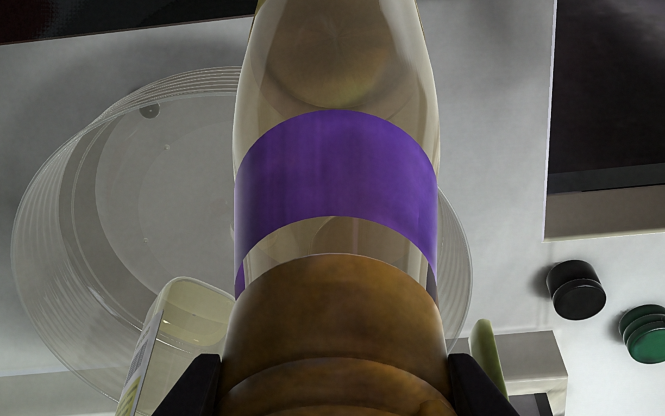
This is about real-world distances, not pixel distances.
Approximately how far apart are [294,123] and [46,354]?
0.43m

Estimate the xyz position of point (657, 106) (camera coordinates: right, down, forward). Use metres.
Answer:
(0.266, -0.083, 0.573)

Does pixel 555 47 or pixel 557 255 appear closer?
pixel 557 255

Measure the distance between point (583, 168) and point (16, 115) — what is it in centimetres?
38.3

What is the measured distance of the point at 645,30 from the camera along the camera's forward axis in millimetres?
694

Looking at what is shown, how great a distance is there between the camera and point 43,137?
39.0 centimetres

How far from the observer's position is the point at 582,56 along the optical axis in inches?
26.14

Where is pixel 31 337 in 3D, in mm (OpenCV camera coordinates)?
(-209, 90, 484)

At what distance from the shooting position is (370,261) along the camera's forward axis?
0.330 feet

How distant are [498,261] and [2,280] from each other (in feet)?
1.05

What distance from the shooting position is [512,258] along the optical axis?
17.36 inches

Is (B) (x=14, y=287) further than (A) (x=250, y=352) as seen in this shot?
Yes

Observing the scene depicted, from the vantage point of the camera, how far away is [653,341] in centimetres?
45.4

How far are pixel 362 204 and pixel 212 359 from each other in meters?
0.03

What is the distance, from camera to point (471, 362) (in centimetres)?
9.6

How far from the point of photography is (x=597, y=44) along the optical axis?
2.232ft

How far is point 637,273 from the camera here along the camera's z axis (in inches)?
17.65

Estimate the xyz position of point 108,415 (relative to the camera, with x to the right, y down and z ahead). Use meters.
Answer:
(-0.151, 0.140, 0.469)

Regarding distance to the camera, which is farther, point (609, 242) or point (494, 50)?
point (609, 242)

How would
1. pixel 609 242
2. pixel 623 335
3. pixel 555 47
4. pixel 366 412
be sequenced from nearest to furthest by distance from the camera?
pixel 366 412
pixel 609 242
pixel 623 335
pixel 555 47

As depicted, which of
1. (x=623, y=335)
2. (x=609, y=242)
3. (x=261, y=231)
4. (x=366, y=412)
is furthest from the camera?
(x=623, y=335)

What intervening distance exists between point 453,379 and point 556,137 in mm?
492
